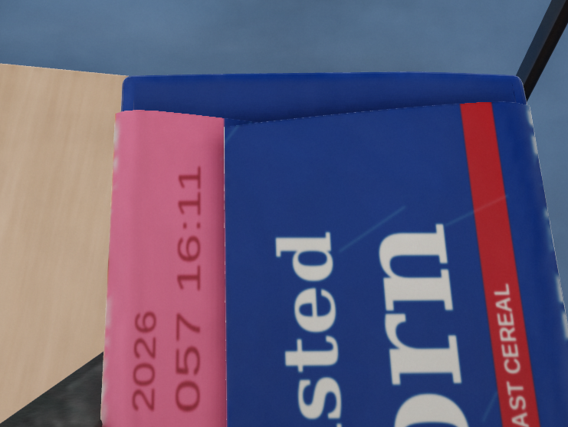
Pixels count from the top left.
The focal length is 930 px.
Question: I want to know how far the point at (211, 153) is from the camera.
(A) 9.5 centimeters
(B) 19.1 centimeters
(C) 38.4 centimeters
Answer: A

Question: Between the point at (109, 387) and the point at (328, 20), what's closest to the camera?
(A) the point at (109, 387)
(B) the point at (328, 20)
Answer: A

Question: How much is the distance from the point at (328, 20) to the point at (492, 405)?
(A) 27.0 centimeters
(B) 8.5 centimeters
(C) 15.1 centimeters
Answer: A

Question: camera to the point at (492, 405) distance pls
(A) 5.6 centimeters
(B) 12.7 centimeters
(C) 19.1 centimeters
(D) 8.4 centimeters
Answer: D

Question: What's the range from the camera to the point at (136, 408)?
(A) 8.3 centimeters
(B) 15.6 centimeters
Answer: A

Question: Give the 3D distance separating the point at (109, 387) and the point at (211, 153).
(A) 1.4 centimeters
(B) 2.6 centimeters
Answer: B

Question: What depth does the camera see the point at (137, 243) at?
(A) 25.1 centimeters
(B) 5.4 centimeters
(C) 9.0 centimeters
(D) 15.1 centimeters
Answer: C

